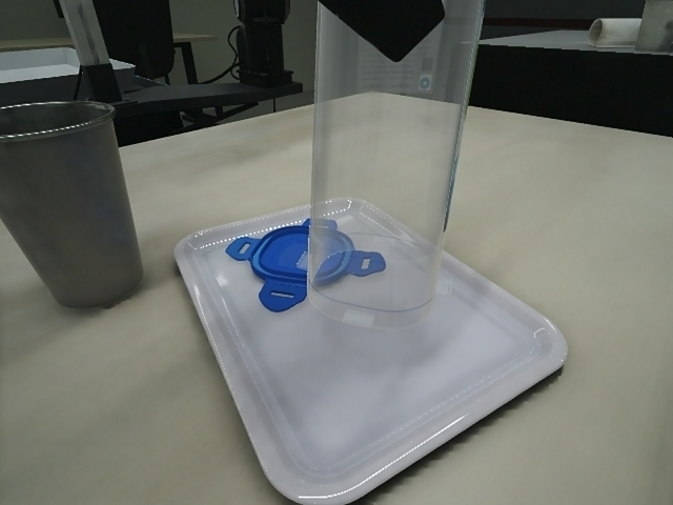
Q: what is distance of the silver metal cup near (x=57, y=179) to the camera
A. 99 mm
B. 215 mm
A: B. 215 mm
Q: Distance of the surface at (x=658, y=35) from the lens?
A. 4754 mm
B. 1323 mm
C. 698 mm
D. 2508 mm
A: C. 698 mm
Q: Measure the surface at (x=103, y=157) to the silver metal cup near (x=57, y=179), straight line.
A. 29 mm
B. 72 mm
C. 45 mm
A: A. 29 mm
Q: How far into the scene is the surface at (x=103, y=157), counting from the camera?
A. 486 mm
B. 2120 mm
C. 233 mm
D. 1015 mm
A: C. 233 mm
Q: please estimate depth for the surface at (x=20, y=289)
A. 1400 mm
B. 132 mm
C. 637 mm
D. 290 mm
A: D. 290 mm
